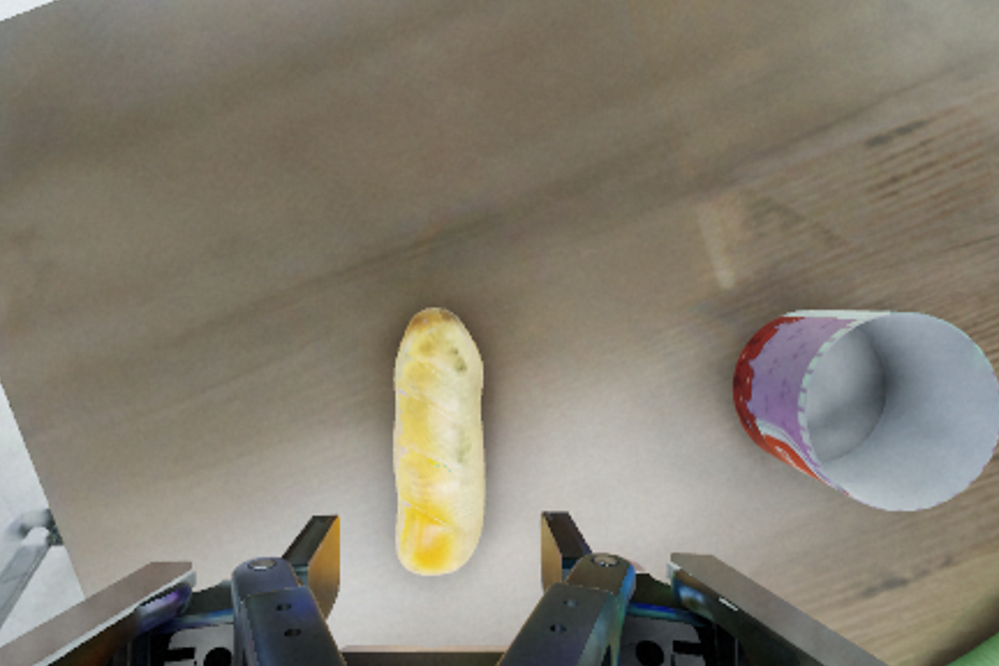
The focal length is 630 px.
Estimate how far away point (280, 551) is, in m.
0.254
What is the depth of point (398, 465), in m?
0.237
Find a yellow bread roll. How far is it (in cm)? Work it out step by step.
Location: (442, 341)
Edges: (436, 308), (441, 573)
Apparent size = √((441 − 436)² + (573 − 308)²) = 265 px
Real size ≈ 9.9 cm
Depth = focal length × real size ÷ apparent size = 630 × 9.9 ÷ 265 = 23.5 cm
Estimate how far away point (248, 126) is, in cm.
25.3
